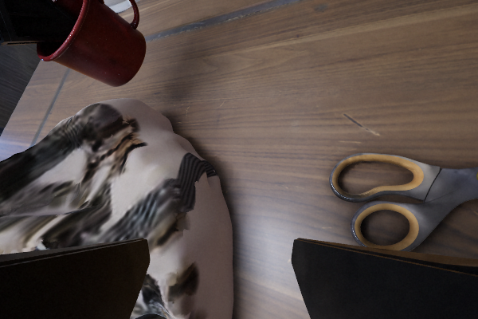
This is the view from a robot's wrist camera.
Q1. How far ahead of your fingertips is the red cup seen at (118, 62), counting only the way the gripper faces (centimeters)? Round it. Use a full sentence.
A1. Along the gripper's pointing direction, the red cup seen at (118, 62) lies ahead of the fingertips by 20 cm.

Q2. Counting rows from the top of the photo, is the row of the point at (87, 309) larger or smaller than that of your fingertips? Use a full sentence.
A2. The row number is larger for the point at (87, 309).

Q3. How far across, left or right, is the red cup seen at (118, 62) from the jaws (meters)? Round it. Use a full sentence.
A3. The off-center distance of the red cup seen at (118, 62) from the gripper centerline is 0.12 m to the left.

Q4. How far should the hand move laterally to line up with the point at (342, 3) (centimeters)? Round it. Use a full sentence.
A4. The lateral offset of the point at (342, 3) from the gripper fingertips is 15 cm to the right.

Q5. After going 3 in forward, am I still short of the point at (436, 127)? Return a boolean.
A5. True

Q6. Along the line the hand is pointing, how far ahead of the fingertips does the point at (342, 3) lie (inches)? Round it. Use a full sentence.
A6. The approach-axis offset between the TCP and the point at (342, 3) is 10 in.

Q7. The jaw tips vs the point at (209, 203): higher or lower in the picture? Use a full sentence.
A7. The jaw tips are lower in the picture.

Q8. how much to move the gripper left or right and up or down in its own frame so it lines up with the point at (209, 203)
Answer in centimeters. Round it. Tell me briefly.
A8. Go 1 cm to the left and 7 cm down.

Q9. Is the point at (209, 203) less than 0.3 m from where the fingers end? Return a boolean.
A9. True

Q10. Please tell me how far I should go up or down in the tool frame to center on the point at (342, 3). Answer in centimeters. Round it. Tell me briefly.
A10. Move the gripper 13 cm up.

